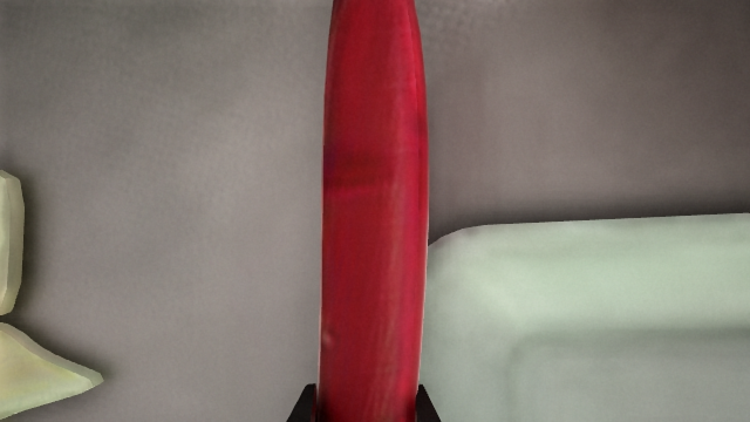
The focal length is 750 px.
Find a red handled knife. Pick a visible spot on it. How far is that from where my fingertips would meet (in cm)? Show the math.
Where the fingertips would meet: at (365, 394), depth ≈ 14.0 cm
Red handled knife: at (375, 48), depth ≈ 12.7 cm
Ahead = object depth - fingertip depth = 12.7 - 14.0 = -1.3 cm
Right of the fingertips ≈ 0.2 cm
Down from the fingertips ≈ -6.2 cm
Straight-line distance = √(ahead² + right² + down²) = √((-1.3)² + 0.2² + (-6.2)²) = 6.3 cm
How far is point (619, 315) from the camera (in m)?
0.163
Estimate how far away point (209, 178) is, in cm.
18.9
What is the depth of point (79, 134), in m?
0.194
